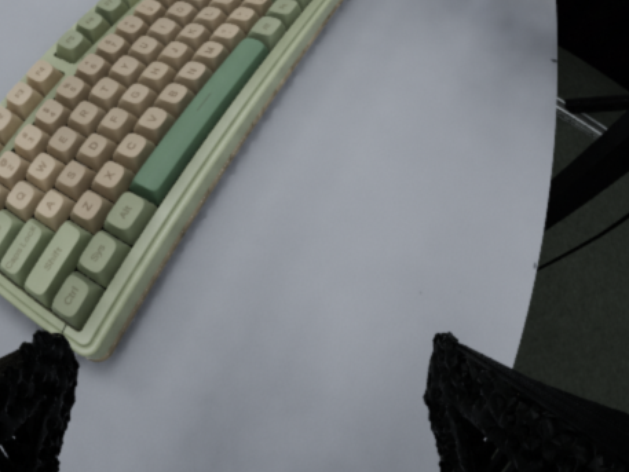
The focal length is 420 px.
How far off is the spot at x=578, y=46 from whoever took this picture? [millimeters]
Looks like 1311mm.
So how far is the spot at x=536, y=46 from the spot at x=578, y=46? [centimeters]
My estimate is 144.7cm.
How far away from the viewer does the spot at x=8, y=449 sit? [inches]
2.5in.
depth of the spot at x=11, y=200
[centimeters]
Close to 17.0cm.
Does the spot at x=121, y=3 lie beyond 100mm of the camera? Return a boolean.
True
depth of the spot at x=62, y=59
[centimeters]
That's 20.7cm.
